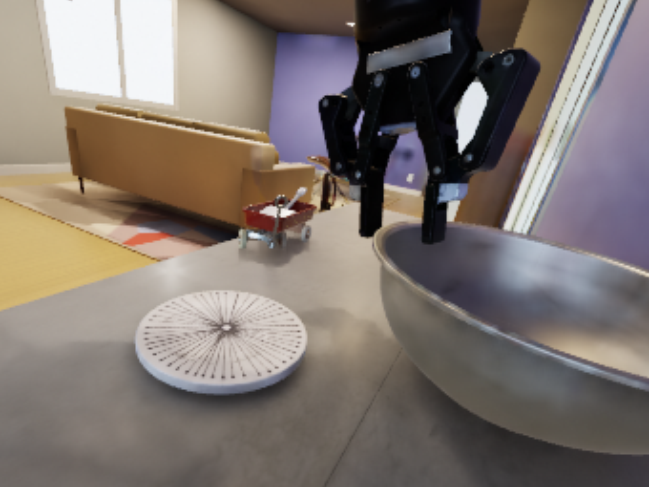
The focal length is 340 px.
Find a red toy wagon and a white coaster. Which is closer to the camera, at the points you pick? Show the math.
Red toy wagon: at (266, 228), depth ≈ 34.8 cm
White coaster: at (203, 337), depth ≈ 20.6 cm
Depths: 20.6 < 34.8
Answer: white coaster
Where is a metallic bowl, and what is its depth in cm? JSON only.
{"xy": [466, 295], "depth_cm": 27.8}
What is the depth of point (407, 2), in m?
0.179
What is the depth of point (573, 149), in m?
1.125
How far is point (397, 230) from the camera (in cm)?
23.7
